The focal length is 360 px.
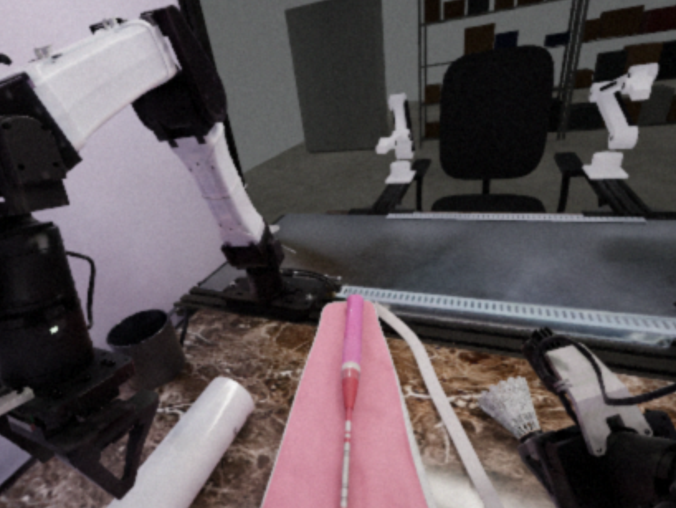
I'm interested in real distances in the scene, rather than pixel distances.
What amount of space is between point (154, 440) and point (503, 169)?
1.776 m

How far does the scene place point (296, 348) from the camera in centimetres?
57.3

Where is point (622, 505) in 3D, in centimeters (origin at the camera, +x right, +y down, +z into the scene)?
(19.9, 17.7, 25.7)

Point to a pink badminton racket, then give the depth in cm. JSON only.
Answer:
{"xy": [352, 326], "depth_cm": 51.7}

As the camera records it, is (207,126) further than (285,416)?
No

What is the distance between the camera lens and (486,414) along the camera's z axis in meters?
0.435

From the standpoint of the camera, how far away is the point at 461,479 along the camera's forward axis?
371 mm

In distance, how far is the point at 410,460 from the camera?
1.189 feet

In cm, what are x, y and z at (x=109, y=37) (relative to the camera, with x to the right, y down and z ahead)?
(-19.8, -18.6, 30.0)

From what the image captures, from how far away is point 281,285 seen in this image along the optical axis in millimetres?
662

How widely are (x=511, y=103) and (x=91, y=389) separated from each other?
186.6cm

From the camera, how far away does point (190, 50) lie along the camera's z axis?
37.5 centimetres

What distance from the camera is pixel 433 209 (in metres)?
1.757

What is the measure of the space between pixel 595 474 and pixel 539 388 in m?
0.199

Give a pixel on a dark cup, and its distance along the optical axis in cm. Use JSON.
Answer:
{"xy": [157, 348], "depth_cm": 50.6}

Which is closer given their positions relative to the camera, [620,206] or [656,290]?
[656,290]

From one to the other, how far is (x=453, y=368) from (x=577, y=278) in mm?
321

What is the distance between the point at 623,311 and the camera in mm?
564

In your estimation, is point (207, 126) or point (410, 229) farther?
point (410, 229)
